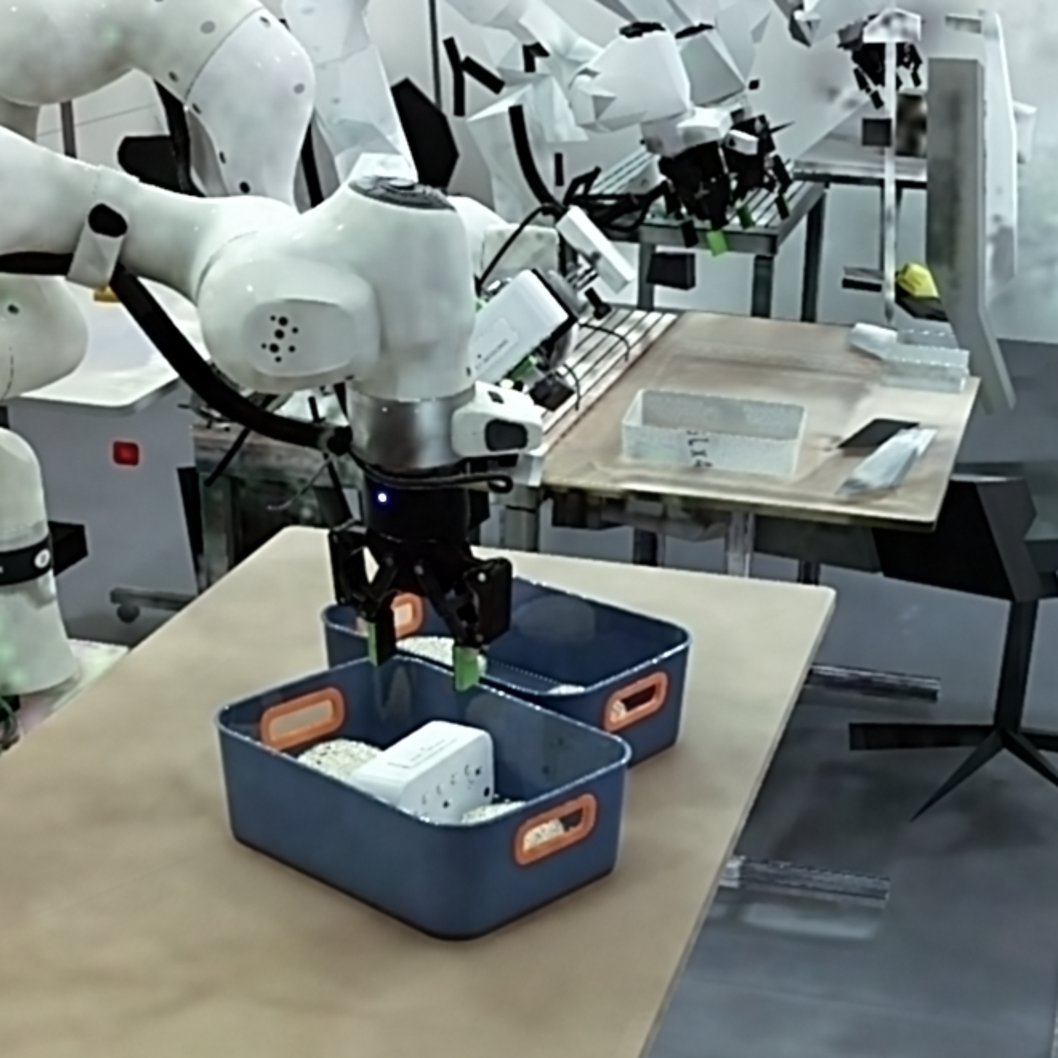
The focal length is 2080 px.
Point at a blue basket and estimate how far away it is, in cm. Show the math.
Pixel: (549, 775)
Endpoints: (214, 716), (612, 871)
Size in the image = sqrt((612 - 214)^2 + (871 - 716)^2) = 427 px
Real size ≈ 32.2 cm
Distance from the camera = focal length * real size / size in the image = 2080 * 32.2 / 427 = 156.9 cm
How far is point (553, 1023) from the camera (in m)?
1.373
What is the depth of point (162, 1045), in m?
1.322
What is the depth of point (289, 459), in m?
3.146
